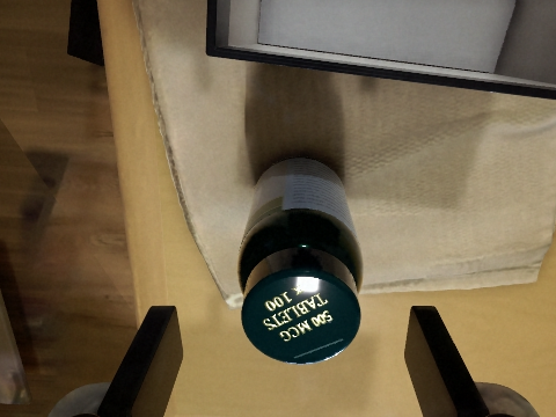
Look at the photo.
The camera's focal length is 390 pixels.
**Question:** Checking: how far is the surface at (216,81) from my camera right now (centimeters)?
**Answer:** roughly 20 centimeters

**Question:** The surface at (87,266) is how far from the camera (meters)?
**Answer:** roughly 1.18 meters

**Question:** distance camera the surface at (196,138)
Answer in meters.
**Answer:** roughly 0.21 meters

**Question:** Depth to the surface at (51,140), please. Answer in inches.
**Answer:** roughly 40 inches

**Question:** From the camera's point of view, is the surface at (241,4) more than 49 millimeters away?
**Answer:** yes

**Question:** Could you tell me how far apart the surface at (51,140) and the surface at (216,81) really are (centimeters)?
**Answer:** roughly 101 centimeters

